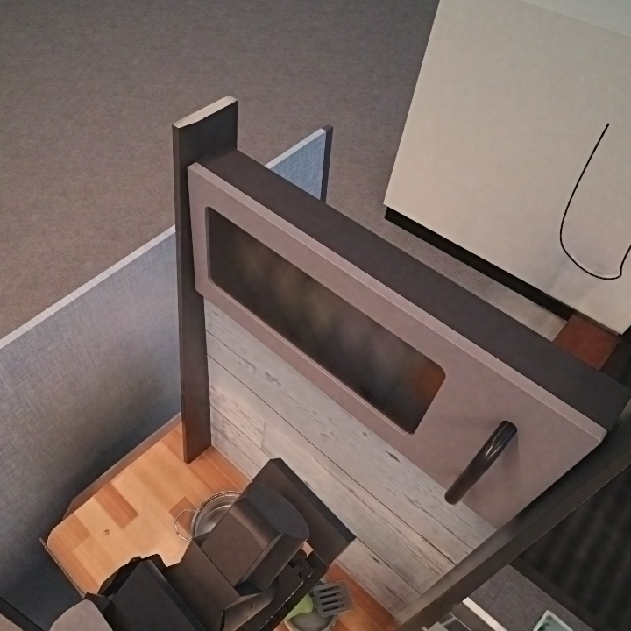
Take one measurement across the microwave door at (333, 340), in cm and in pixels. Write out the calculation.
Actual span ≈ 31.5 cm
Edges: (192, 248), (552, 483)
Span in pixels = √((552 - 192)² + (483 - 248)²) = 430 px
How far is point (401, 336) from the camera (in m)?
0.35
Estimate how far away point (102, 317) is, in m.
0.73
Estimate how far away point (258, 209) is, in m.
0.39
